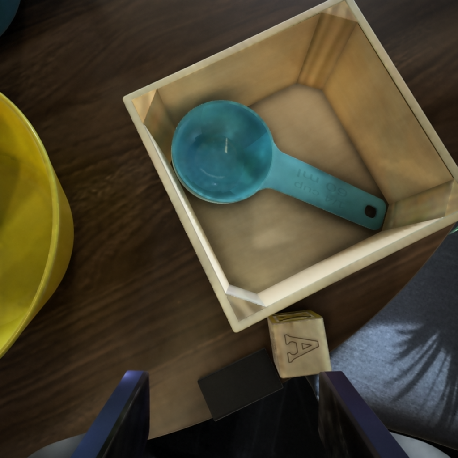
How far the fingers are from the blue scoop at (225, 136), in inches? -> 6.0 in
How far the fingers are from the wooden cube, in inches? -> 2.8 in
How far the fingers are from the surface at (325, 31), in inches? -> 7.3 in
How far the fingers are from the surface at (125, 92), in inches? -> 8.4 in
How far the fingers are from the surface at (315, 10), in inches? -> 7.2 in
